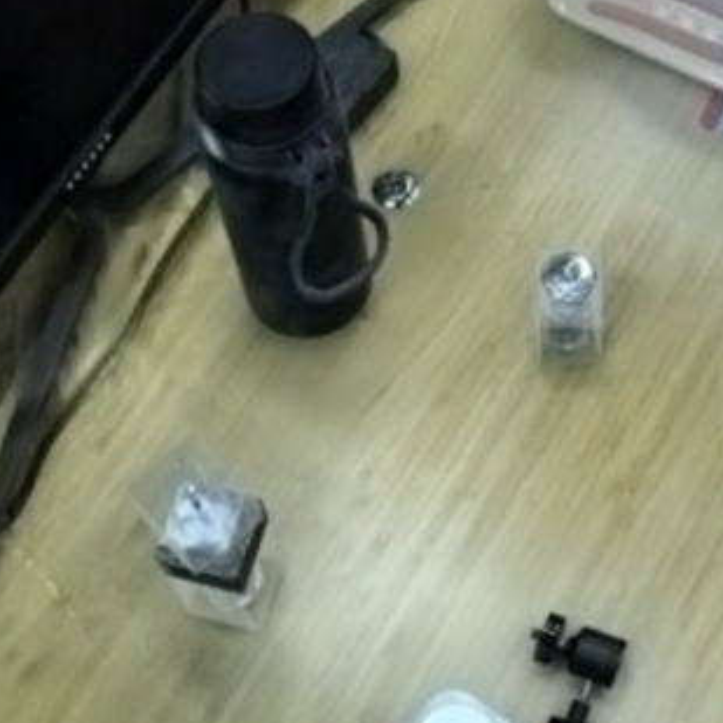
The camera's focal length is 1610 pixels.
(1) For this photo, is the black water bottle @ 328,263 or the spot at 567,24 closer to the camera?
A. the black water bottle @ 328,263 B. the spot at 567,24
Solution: A
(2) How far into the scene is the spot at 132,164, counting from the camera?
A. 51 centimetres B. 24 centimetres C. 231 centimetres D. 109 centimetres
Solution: D
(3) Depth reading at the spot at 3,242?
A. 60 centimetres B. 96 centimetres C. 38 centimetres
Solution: B
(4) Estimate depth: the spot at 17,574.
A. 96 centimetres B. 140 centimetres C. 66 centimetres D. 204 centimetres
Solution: A
